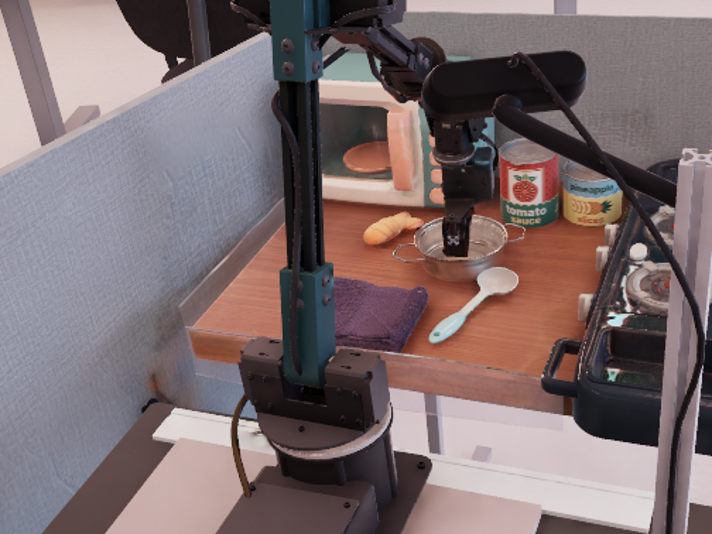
Between point (136, 485) and the white spoon at (489, 286), how far is it?
=> 40.7 centimeters
Between the metal pot at (485, 245) and point (459, 516), how far is it?
=> 41.3 centimeters
Between point (284, 459) and point (311, 404), how far is it?
=> 4.6 centimeters
Between point (223, 202) and point (520, 89), how far is it?
=> 68.2 centimeters
Does the white spoon at (489, 286) fall at a range of less than 50 centimeters from the camera?
=> no
